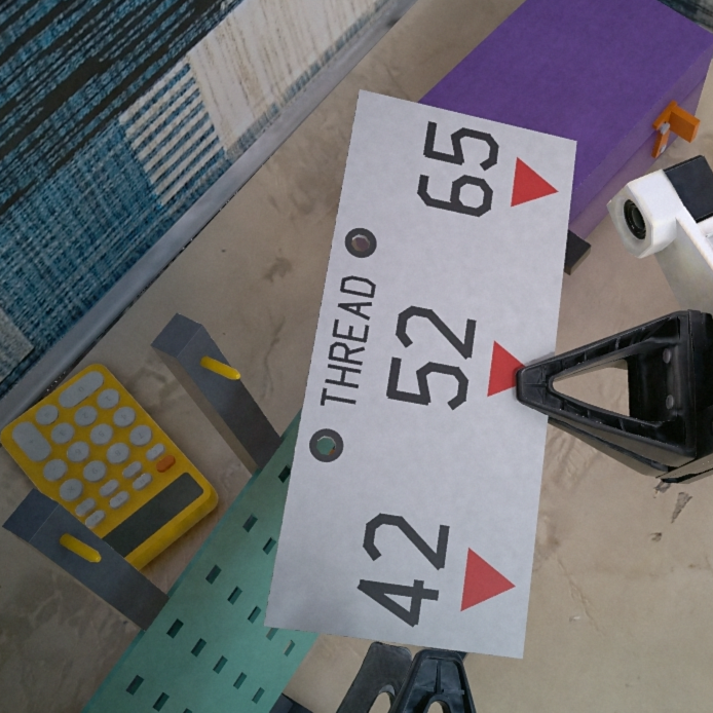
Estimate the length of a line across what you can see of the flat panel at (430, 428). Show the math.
True span: about 23.5 cm
Opposite edges: (392, 642), (486, 119)
Span in pixels = sqrt((486 - 392)^2 + (642 - 119)^2) = 531 px
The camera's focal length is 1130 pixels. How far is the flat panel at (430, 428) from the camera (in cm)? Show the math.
Distance from the camera = focal length * true span / span in pixels = 1130 * 23.5 / 531 = 50.0 cm
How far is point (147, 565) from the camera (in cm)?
73.5
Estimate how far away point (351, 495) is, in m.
0.456
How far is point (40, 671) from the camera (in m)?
0.702
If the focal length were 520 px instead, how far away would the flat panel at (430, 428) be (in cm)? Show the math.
Distance from the camera = focal length * true span / span in pixels = 520 * 23.5 / 531 = 23.0 cm
